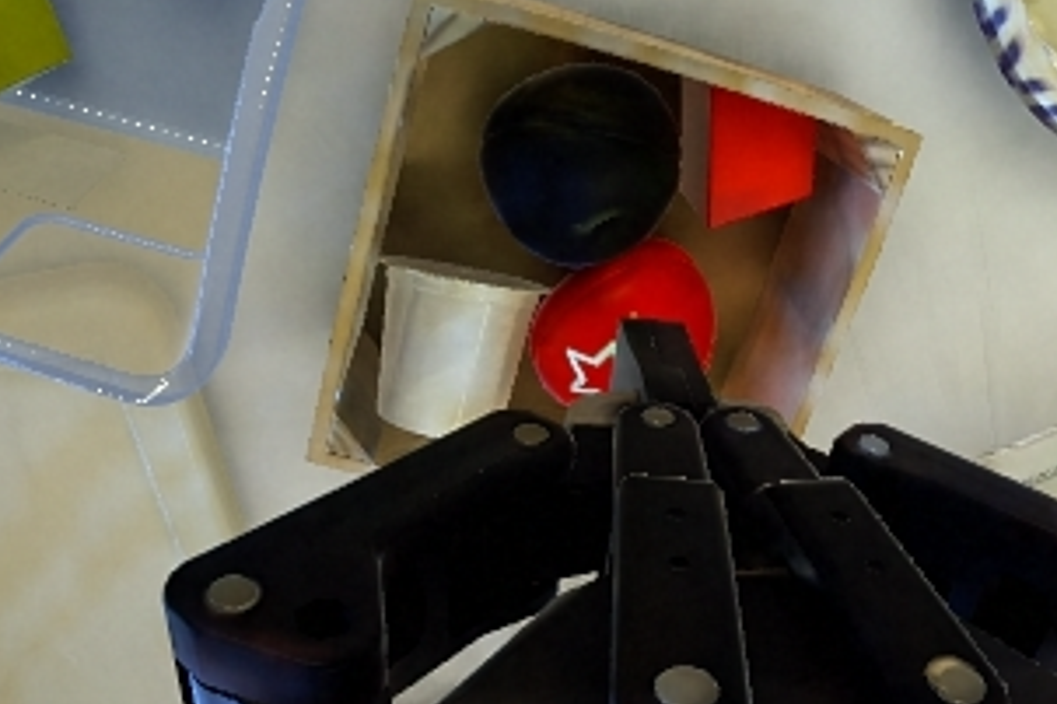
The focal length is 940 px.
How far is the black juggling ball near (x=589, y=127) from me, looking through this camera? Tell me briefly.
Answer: It's roughly 229 millimeters from the lens.
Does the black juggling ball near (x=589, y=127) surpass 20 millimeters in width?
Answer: yes
